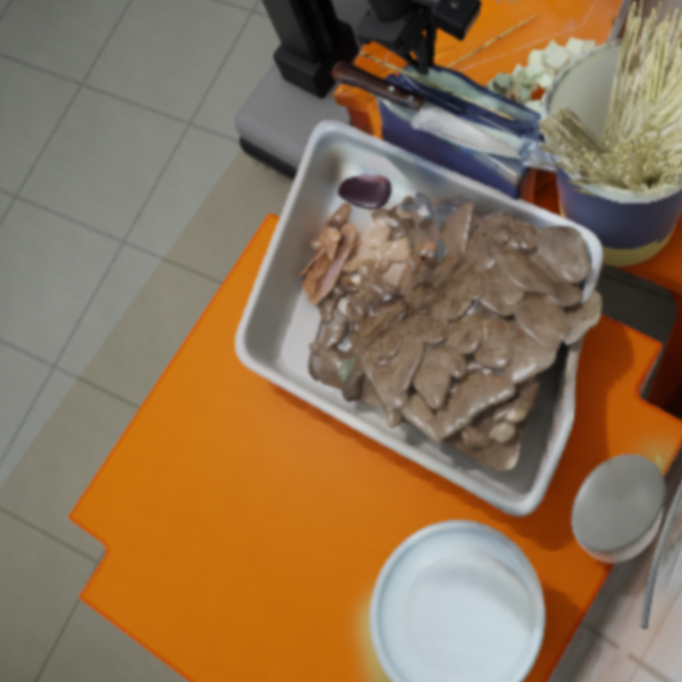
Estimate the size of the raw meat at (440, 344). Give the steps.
Physical size ~ 30.3 cm
Edges: (393, 427), (512, 219)
Size in pixels = sqrt((512 - 393)**2 + (427 - 219)**2) = 240 px
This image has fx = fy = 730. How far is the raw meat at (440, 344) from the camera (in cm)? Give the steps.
Distance = focal length * physical size / size in pixels = 730 * 30.3 / 240 = 92.2 cm
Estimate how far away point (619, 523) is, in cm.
73.3
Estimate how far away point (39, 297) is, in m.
1.97
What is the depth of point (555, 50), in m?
1.03
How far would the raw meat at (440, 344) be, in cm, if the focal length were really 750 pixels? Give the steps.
Distance = focal length * physical size / size in pixels = 750 * 30.3 / 240 = 94.7 cm
